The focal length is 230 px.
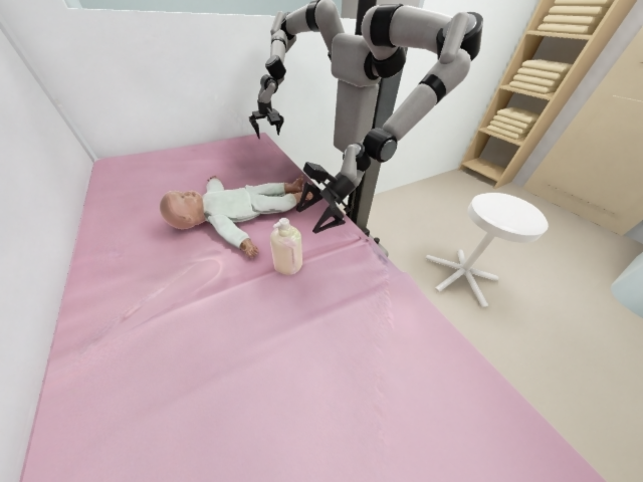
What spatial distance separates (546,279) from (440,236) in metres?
0.723

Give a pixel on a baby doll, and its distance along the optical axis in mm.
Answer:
[191,203], 723 mm

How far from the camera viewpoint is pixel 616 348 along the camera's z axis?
4.258ft

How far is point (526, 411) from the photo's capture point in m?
0.456

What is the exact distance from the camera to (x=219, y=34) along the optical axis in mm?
1033

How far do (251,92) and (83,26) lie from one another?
627 mm

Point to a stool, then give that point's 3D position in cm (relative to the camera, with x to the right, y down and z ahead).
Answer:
(497, 210), at (90.1, -15.7, 119.2)

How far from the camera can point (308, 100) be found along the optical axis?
1408 mm

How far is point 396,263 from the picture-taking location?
167.8 centimetres

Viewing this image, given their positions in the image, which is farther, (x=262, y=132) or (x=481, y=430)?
(x=262, y=132)

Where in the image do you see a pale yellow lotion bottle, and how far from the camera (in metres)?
[286, 241], 0.572 metres

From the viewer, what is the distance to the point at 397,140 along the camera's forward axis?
541 mm

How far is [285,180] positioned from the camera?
102.5 centimetres

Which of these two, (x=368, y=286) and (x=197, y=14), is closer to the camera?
(x=368, y=286)

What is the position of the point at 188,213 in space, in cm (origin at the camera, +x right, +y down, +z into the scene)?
(-41.4, -8.6, 72.6)

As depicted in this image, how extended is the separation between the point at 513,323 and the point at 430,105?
1477mm

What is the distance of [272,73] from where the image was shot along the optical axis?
2.912 feet

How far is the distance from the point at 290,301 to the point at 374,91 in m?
0.813

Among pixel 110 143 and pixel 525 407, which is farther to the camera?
pixel 110 143

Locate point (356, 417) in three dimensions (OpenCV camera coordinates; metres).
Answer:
(0.065, 0.332, 0.439)
